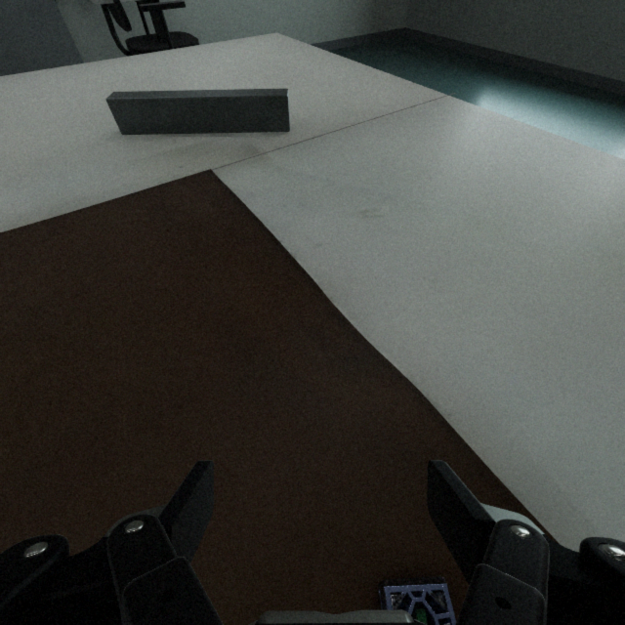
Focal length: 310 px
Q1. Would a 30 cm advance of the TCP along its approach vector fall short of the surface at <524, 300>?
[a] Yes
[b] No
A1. b

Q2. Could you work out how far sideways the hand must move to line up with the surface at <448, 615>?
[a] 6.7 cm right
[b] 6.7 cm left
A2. a

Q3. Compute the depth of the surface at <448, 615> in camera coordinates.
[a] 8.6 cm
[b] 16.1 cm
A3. b

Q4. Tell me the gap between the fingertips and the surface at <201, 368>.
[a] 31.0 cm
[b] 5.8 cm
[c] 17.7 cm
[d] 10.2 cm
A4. c

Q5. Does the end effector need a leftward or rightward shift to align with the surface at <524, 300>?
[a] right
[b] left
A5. a

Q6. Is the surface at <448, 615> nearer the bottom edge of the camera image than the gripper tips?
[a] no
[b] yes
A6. b

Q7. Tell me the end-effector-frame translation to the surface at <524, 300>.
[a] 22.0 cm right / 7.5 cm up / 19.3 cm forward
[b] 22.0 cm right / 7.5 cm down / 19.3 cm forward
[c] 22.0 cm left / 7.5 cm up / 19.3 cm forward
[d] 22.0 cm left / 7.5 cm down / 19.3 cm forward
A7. a

